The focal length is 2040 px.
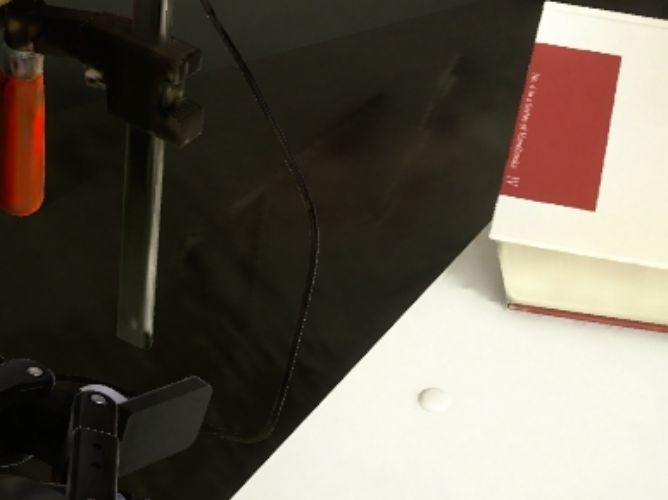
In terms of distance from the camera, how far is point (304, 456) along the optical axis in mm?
801

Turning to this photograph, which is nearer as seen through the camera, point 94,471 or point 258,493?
point 94,471

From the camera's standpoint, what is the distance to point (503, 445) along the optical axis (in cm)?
81.4

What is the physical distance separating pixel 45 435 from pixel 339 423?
0.909 ft

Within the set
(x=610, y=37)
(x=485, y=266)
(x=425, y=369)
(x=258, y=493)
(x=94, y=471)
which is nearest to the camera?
(x=94, y=471)

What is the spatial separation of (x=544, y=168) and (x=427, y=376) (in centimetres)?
11.4

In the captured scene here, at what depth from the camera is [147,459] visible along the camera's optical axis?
576 millimetres

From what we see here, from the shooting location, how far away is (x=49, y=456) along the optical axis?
0.56 meters

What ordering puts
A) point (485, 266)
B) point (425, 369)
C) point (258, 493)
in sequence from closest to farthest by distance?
point (258, 493), point (425, 369), point (485, 266)

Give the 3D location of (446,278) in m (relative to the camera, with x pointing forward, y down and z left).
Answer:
(0.894, 0.013, -0.049)

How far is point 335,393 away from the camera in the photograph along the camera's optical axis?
831mm

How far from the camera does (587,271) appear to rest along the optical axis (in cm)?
86.2

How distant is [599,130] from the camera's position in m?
0.92

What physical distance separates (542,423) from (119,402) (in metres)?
0.30

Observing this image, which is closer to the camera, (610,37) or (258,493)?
(258,493)

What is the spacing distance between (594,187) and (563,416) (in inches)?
4.36

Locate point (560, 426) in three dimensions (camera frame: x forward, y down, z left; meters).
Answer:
(0.825, 0.072, -0.092)

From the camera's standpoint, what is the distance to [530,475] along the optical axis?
0.80 meters

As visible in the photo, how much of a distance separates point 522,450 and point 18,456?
0.30m

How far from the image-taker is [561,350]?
862 mm

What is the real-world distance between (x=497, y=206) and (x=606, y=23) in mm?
164

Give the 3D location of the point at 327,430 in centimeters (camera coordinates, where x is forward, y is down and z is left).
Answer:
(81.4, 7.2, 0.3)
